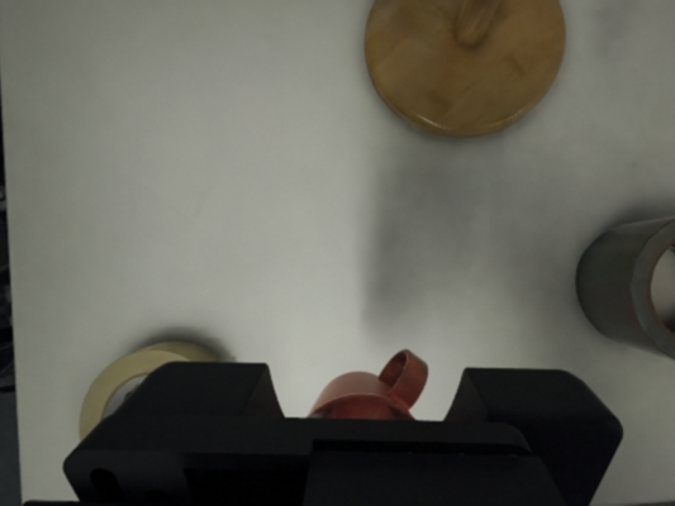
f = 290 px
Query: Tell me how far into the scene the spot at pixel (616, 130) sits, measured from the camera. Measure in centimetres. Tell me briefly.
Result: About 22.2 cm from the camera.
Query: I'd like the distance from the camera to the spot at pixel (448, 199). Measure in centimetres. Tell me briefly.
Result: 23.6 cm or so.
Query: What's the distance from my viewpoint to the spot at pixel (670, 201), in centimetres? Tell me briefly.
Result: Maybe 21.4 cm.
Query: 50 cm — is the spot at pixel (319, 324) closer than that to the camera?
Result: Yes
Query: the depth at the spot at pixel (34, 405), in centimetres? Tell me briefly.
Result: Estimated at 27.0 cm.
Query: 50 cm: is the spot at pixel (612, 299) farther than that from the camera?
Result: No
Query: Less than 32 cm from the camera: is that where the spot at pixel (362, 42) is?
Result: Yes
